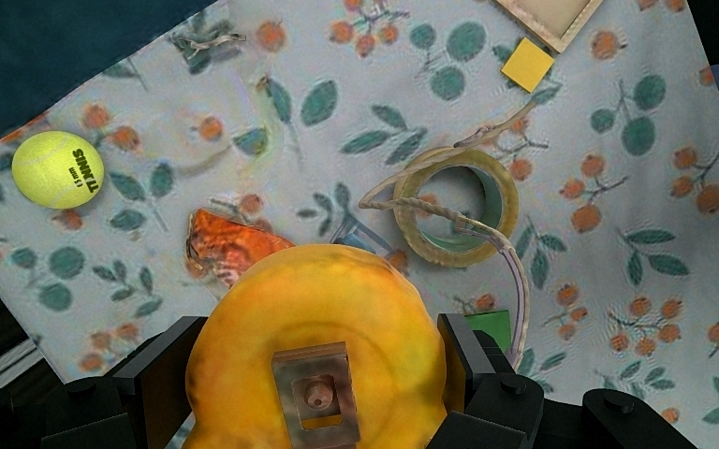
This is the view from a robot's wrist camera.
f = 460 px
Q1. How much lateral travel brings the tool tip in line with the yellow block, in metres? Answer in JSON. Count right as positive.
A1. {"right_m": 0.156}

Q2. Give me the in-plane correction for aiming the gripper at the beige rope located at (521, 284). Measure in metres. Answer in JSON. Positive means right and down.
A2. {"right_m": 0.065, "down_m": -0.012}

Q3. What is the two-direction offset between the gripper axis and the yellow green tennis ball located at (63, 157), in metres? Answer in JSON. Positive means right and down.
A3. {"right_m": -0.230, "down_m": -0.041}

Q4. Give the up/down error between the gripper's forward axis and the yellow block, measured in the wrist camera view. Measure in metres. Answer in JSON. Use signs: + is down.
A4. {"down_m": -0.122}

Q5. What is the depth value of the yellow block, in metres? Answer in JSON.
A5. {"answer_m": 0.417}

